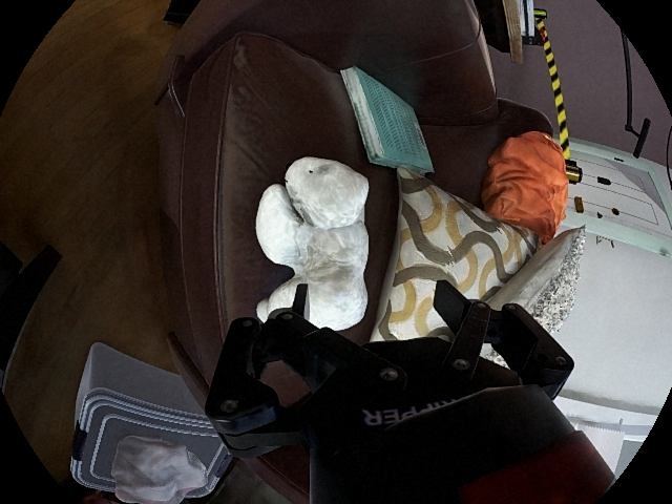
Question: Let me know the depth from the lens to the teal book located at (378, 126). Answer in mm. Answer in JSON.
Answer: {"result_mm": 304}

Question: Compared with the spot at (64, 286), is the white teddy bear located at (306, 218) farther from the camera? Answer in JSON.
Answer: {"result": false}

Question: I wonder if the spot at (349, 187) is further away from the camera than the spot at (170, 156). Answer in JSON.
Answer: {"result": false}

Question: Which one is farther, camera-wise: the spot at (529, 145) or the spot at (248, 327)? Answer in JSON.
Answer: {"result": "spot at (529, 145)"}

